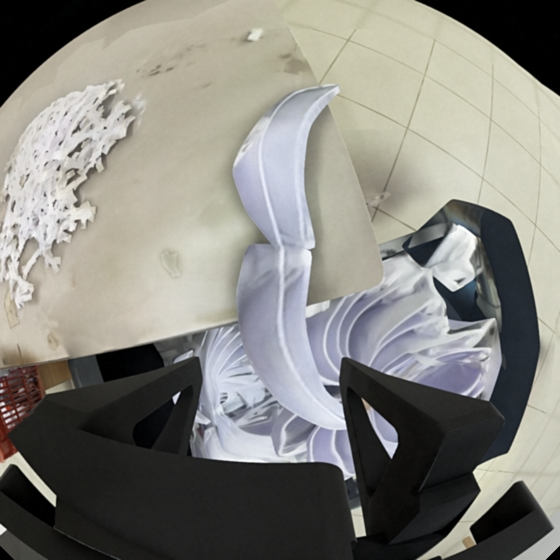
Input: what sideways move puts the gripper in line with the dark navy fabric located at (x=519, y=351), in m? Just the number. Use signs: + is right.
Output: +0.268
Input: How far in the gripper's pointing direction does the dark navy fabric located at (x=519, y=351) lie beyond the fingertips, in m? Just the number.
Output: 0.070
Input: gripper pushed 0.023 m where it points... still short of the pale lavender curved fabric located at (x=271, y=203)? Reply YES or NO.
Output: YES
Input: How far forward, along the gripper's axis, is the spot at pixel (x=208, y=439) from the tips of the jaws, in m? Just the number.
Output: 0.163
Input: Where is the spot at pixel (x=486, y=275) left-right relative to the gripper fingers, and how far, in m? Just the number. Positive means right.
Output: +0.232
